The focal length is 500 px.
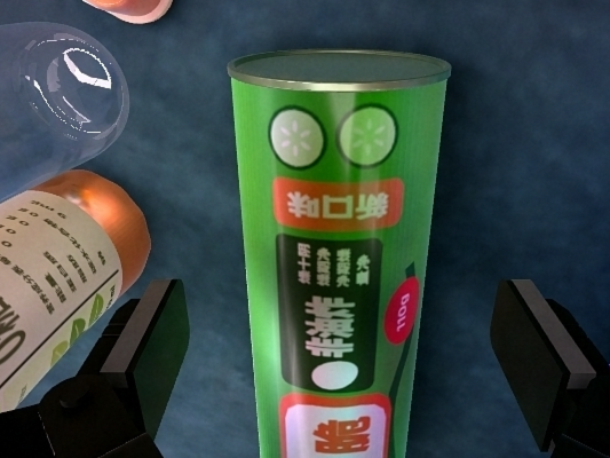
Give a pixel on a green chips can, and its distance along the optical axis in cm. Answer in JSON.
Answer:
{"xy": [307, 251], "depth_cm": 14.8}

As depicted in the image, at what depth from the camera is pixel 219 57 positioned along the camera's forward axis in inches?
7.75

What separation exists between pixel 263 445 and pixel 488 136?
155 millimetres

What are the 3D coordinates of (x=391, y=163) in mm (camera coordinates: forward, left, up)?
(137, -24, 18)

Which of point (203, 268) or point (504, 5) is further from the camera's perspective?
point (203, 268)

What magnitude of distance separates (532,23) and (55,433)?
0.18m

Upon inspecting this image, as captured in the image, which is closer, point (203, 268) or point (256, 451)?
point (203, 268)

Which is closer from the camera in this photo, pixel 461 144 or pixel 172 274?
pixel 461 144

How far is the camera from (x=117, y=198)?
0.22 metres

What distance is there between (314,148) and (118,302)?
0.579ft

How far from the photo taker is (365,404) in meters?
0.18

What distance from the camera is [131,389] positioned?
0.10 metres

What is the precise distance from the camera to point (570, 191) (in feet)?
0.63

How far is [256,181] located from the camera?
0.489 ft

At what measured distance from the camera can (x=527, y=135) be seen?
185 millimetres

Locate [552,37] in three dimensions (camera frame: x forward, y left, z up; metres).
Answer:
(0.169, -0.085, 0.066)

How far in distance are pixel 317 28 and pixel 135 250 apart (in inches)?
4.75

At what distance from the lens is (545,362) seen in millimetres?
103
